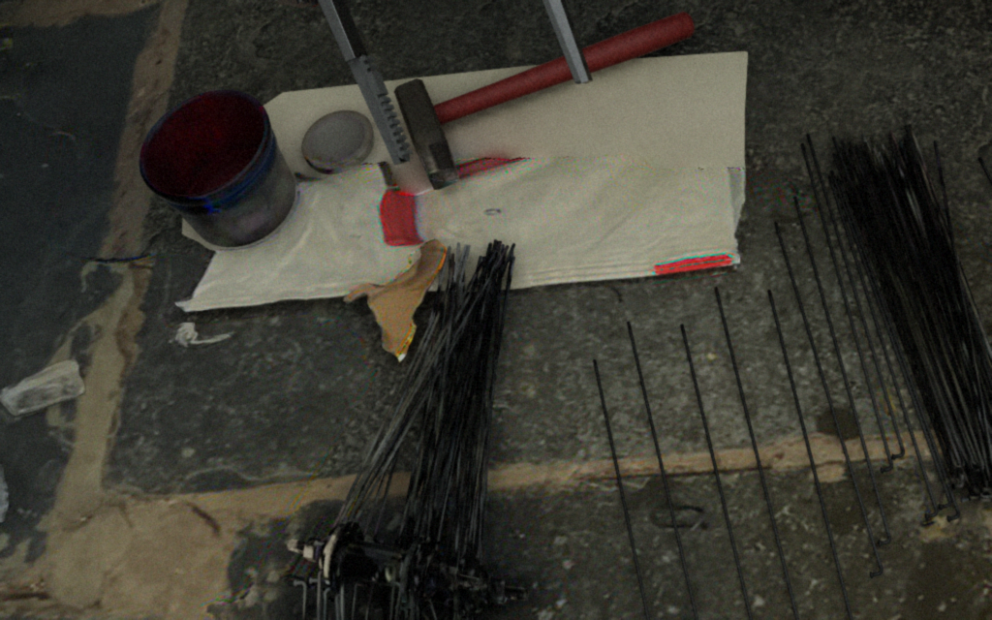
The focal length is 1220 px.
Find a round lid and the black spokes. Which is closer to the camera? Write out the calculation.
Round lid: at (340, 139), depth ~ 97.4 cm
Black spokes: at (459, 599), depth ~ 72.2 cm
Depths: 72.2 < 97.4
Closer to the camera: black spokes
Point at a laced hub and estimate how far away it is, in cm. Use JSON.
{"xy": [394, 569], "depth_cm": 69.9}
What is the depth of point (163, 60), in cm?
109.5
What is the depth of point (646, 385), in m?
0.806
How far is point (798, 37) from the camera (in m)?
0.931
